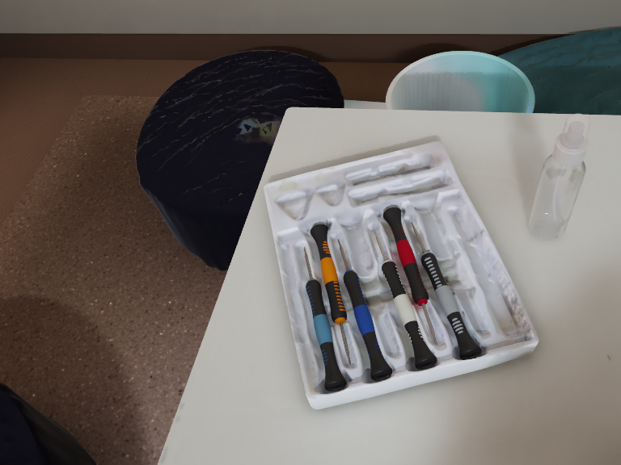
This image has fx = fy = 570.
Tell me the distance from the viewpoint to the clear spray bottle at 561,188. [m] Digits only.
0.451
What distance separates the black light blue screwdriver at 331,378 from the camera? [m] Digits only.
0.441
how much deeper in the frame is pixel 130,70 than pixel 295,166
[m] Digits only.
1.392
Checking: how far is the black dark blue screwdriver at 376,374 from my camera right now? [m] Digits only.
0.439
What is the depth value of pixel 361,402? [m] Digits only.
0.449
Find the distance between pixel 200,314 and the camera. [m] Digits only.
1.374
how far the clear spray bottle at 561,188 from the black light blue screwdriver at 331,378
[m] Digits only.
0.233
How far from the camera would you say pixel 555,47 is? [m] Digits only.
1.459
